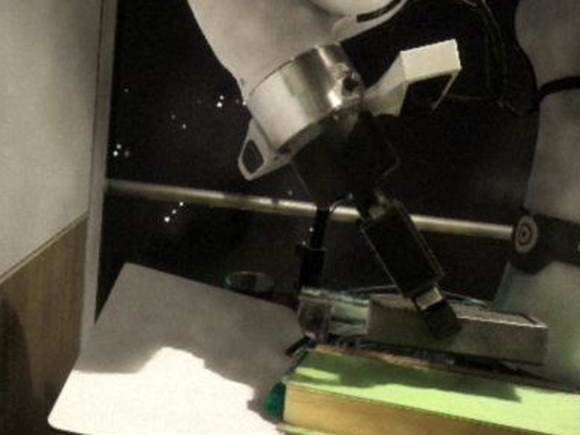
In this picture, how far from the camera is the spot at column 571, row 95? Answer: It's about 46.0 centimeters away.
Between the dark grey duster seen at column 493, row 341 and the spot at column 201, row 317, how much farther out is the latter? Answer: It's 13.0 centimeters deeper.
Of the two, the spot at column 12, row 342 and the spot at column 460, row 0, which is closest to the camera? Answer: It looks like the spot at column 460, row 0 is nearer.
